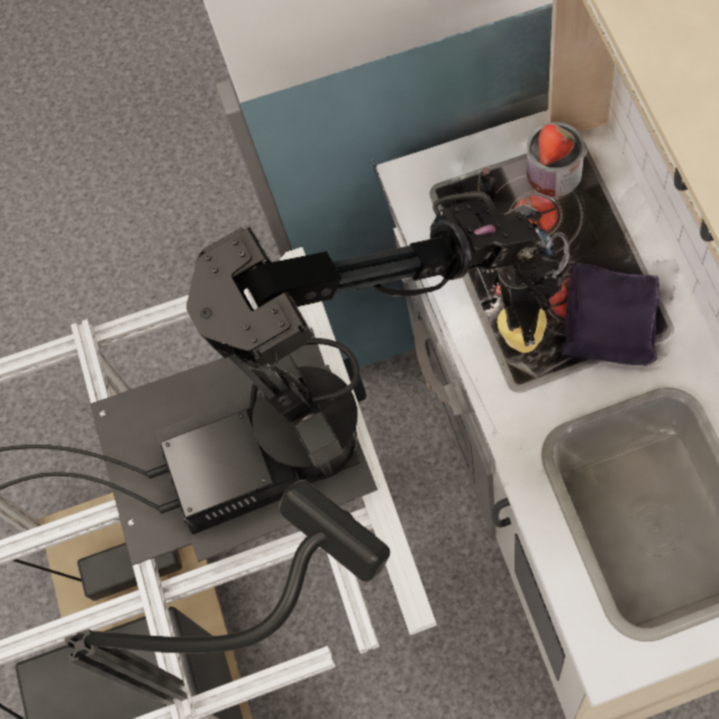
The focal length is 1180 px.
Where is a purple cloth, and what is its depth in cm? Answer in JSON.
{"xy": [622, 311], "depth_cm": 127.2}
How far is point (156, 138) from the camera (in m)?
2.153
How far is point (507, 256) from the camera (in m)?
1.037
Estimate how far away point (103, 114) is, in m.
2.178
